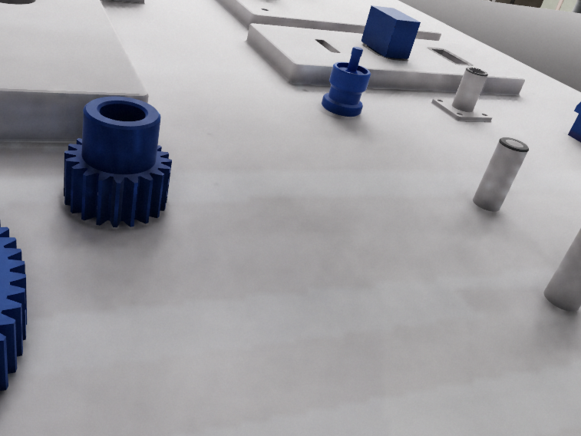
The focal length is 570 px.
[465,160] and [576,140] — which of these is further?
[576,140]

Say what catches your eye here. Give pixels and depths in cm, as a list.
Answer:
- small blue stepped cylinder (355, 77): 19.1 cm
- small blue gear (132, 161): 11.3 cm
- blue rectangular block (387, 31): 23.9 cm

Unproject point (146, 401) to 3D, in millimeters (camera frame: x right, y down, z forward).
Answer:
(-21, 27, 83)

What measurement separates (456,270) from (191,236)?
2.35 inches

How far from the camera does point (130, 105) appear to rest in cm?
11.8

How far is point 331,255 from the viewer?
126mm

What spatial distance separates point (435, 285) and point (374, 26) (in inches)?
6.10

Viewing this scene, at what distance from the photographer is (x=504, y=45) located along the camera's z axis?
1.275 ft

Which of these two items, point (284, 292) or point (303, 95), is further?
point (303, 95)

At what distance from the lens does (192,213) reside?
0.127 metres

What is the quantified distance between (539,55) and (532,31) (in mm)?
86

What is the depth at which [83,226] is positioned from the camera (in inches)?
4.50

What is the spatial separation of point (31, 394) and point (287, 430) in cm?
3.7

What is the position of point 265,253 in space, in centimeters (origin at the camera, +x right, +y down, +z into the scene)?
(-0.5, 0.7, 12.1)

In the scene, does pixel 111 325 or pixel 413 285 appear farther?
pixel 413 285

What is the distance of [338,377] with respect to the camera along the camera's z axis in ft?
0.316

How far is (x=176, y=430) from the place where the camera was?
0.081 metres

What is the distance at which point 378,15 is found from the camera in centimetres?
24.4
